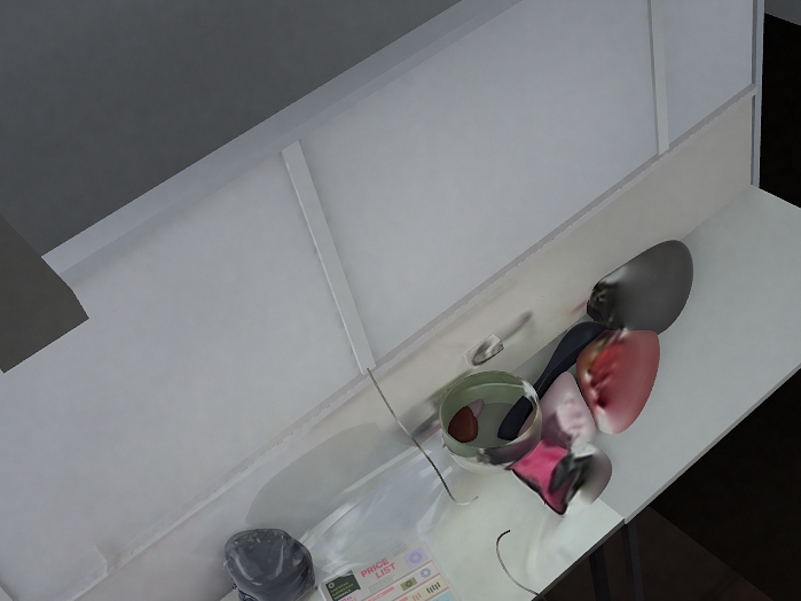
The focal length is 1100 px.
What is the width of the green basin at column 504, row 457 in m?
0.27 m.
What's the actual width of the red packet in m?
0.21 m.
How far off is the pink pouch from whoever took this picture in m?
2.92 m.
